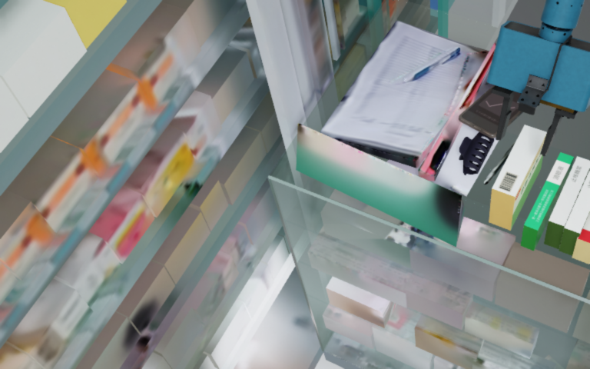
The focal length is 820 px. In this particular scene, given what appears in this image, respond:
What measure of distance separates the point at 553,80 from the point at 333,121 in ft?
1.454

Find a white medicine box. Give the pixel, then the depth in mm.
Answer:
(520,160), 1254 mm

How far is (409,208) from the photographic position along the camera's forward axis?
1.315 metres

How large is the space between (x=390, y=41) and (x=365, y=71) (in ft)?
0.285

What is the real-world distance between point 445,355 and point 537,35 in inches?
30.60

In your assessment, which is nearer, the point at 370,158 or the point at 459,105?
the point at 370,158

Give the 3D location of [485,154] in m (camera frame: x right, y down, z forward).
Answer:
(0.314, -0.050, 1.359)

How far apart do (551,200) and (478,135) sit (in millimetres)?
184

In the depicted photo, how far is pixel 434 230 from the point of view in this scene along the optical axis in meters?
1.307

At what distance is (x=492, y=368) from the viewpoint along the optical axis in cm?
159.6

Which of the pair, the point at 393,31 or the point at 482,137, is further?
the point at 393,31

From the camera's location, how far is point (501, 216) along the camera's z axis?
4.204 ft

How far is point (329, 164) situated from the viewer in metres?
1.371

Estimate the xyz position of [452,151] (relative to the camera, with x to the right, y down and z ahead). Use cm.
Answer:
(26.8, -5.6, 140.0)

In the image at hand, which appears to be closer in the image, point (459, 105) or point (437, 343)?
point (459, 105)

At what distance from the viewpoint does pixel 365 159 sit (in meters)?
1.315

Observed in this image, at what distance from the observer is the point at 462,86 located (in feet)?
4.763

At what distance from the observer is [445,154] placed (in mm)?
1384

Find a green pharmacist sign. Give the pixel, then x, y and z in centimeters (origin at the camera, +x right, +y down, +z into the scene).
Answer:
(435,207), at (21.9, 3.7, 128.2)
